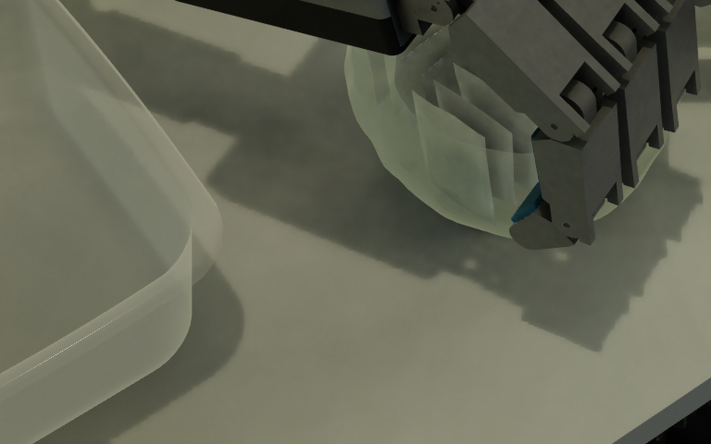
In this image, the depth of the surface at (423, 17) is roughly 618 mm.
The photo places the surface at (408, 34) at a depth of 634 mm.
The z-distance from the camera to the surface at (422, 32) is 626 mm.
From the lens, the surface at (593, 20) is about 626 mm away.
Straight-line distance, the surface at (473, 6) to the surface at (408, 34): 38 mm.
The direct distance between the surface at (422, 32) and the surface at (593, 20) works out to 63 mm.
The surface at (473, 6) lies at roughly 604 mm from the camera.
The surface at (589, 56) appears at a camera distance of 621 mm.
